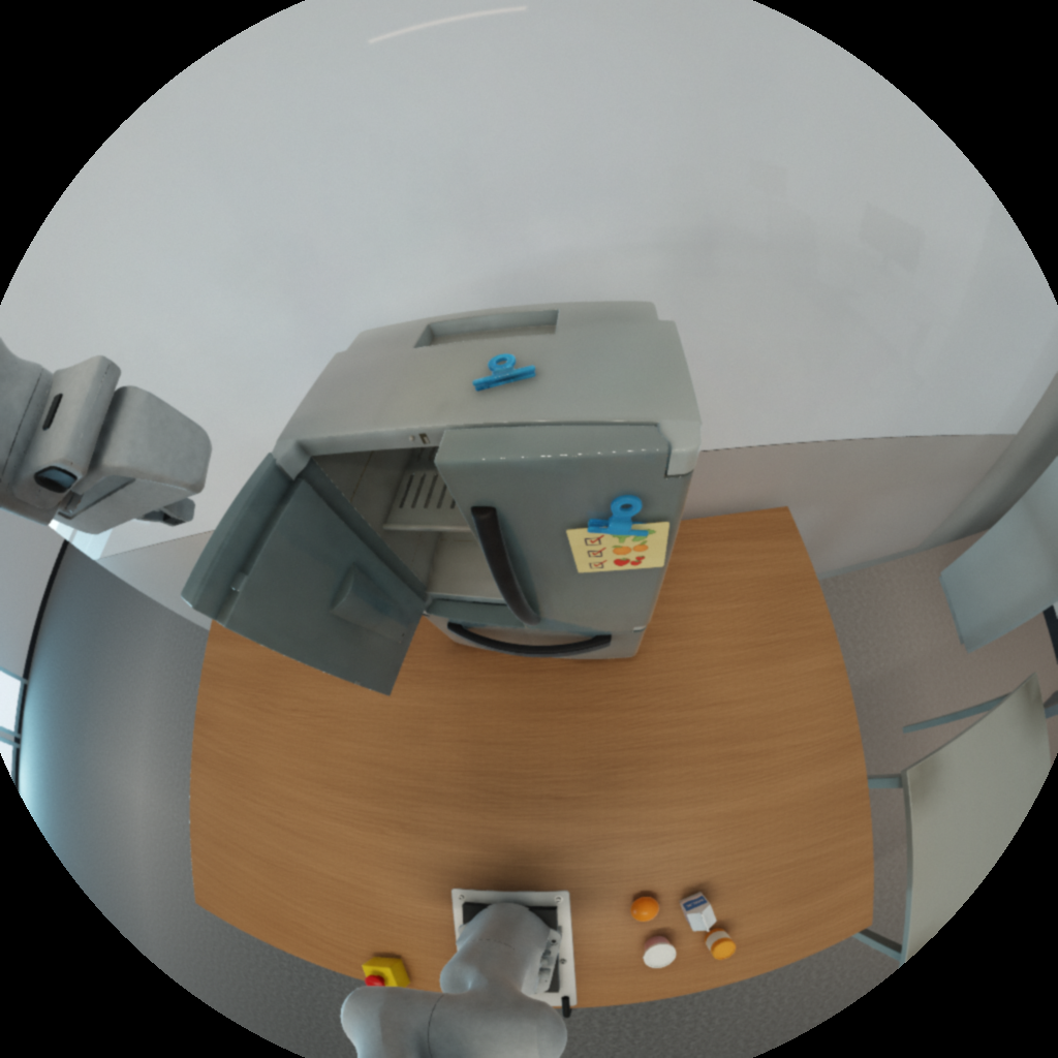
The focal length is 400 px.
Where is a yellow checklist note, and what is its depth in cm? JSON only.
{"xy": [630, 552], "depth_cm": 34.5}
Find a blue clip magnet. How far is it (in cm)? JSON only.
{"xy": [506, 374], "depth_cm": 29.7}
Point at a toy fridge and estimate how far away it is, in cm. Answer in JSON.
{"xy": [330, 549], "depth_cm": 38.4}
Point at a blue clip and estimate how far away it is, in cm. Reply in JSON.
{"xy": [617, 527], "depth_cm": 30.4}
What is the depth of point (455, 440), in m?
0.276
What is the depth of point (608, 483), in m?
0.272
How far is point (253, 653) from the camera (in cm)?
84.7
